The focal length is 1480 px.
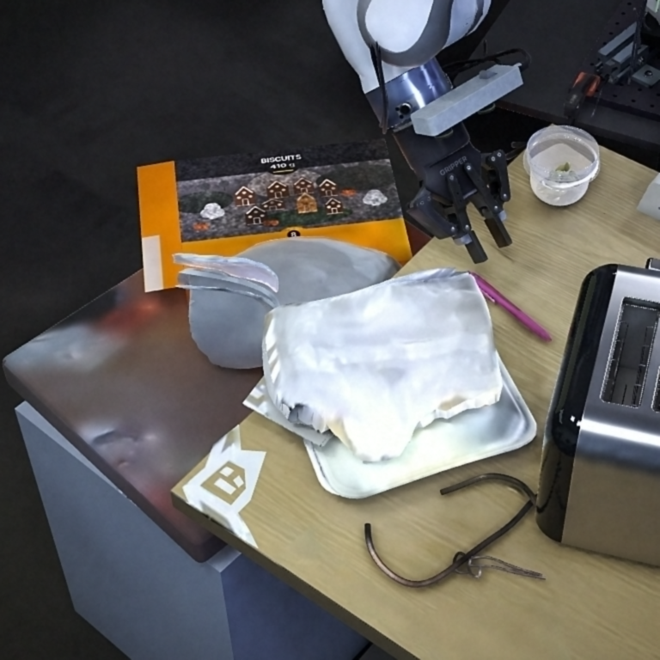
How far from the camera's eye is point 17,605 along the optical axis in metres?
2.324

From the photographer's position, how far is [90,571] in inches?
83.30

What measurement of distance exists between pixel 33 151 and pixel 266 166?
3.622ft

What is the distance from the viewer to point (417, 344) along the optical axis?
5.084ft

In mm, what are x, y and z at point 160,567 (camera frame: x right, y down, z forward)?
(-217, 304, 1892)

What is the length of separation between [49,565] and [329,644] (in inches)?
20.33

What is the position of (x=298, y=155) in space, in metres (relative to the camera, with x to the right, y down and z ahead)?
(-0.044, -0.246, 2.095)

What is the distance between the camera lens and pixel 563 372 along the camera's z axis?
1.414 meters

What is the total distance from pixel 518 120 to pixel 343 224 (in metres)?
1.167

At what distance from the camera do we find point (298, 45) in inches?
128.18

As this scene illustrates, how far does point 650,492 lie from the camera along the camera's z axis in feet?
4.511

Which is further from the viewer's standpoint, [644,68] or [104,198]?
[104,198]

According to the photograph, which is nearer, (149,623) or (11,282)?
(149,623)

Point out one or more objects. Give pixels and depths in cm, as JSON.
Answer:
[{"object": "clear plastic cup", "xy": [540, 150], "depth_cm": 181.8}, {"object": "white plastic bag", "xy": [381, 345], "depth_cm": 154.8}, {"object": "dark brown cord", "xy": [368, 537], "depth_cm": 149.3}, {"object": "pink pen", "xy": [529, 322], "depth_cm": 167.7}]

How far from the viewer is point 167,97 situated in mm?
3150

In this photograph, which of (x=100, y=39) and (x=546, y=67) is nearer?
(x=546, y=67)

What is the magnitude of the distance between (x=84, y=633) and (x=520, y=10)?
1.144 metres

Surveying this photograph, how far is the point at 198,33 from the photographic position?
329.8 centimetres
